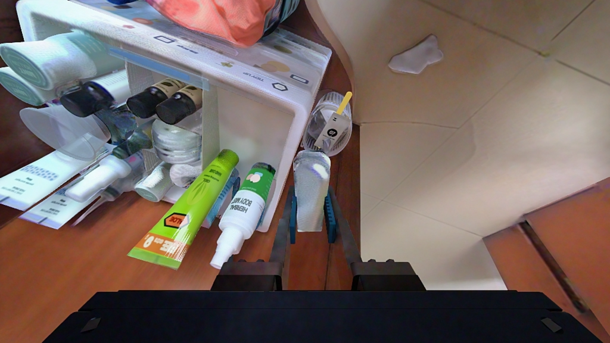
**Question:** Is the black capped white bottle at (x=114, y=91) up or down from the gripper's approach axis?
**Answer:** up

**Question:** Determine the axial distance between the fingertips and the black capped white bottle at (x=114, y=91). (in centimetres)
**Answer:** ~6.1 cm

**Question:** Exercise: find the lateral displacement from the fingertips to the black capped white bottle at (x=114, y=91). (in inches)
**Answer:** left 7.5 in

